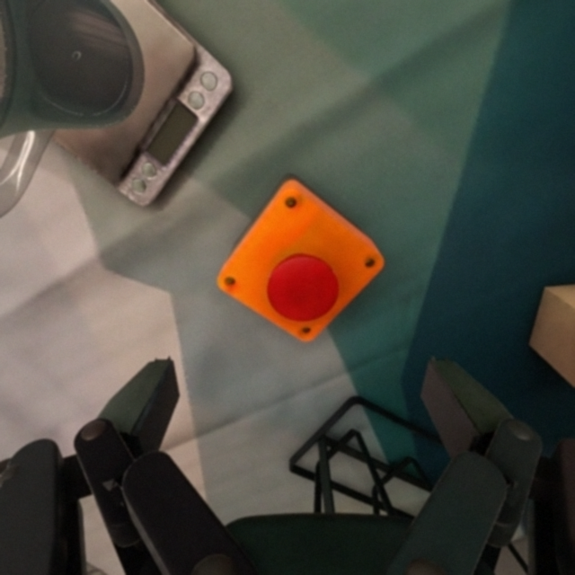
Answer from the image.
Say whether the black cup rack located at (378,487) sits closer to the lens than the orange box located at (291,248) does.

No.

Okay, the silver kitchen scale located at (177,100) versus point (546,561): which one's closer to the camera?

point (546,561)

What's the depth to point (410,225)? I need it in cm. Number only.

26.2

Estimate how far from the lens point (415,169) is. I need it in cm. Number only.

24.4

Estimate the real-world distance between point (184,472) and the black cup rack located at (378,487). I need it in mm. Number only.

230

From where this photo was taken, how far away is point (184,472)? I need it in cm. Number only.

39.2

